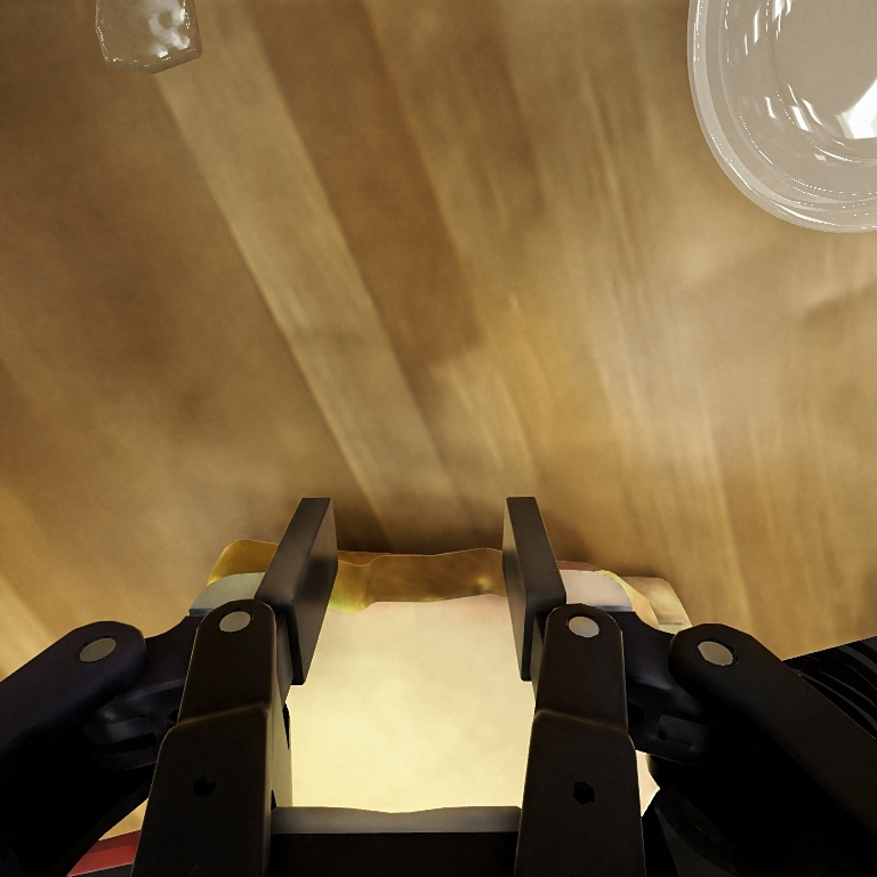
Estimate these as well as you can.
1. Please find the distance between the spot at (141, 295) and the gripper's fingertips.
It's 102 millimetres.
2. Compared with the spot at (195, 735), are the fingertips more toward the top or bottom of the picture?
The fingertips are closer to the top edge than the spot at (195, 735).
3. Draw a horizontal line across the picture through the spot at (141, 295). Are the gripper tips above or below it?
The gripper tips appear below the spot at (141, 295) in the picture.
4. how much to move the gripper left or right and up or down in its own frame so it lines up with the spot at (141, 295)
It's 78 millimetres to the left and 53 millimetres up in the gripper's frame.
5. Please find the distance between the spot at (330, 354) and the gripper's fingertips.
It's 58 millimetres.
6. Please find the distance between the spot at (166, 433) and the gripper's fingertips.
It's 89 millimetres.
